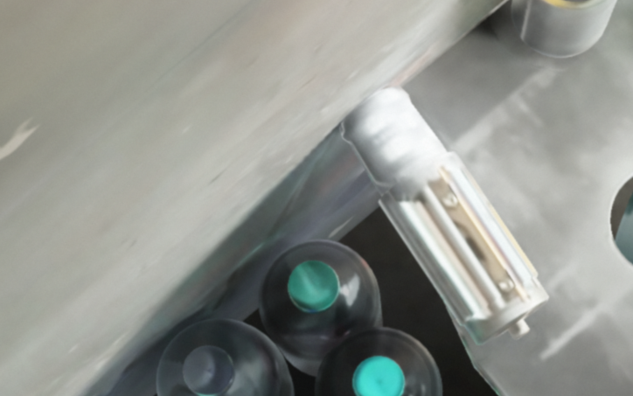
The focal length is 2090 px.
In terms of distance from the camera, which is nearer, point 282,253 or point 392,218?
point 392,218

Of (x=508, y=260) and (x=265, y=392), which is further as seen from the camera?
(x=265, y=392)

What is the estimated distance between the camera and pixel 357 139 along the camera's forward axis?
1.114 metres

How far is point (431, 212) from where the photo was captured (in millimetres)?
1093

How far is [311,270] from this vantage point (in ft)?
4.015

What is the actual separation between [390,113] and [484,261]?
9.4 cm

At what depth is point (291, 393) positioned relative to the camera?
141.7 cm

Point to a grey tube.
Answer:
(539, 24)

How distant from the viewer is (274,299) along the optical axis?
126.6 centimetres

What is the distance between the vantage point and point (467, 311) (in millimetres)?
1096

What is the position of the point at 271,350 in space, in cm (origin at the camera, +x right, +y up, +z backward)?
(-2.8, -9.5, -130.8)

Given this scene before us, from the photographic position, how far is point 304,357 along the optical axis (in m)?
1.298

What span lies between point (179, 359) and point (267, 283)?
0.071m

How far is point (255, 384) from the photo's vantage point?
1.272 metres

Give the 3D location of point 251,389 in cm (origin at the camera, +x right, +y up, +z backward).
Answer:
(-4.0, -11.7, -126.9)

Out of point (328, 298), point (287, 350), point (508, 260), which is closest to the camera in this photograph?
point (508, 260)

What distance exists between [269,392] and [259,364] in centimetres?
2.2

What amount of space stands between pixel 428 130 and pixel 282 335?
0.219m
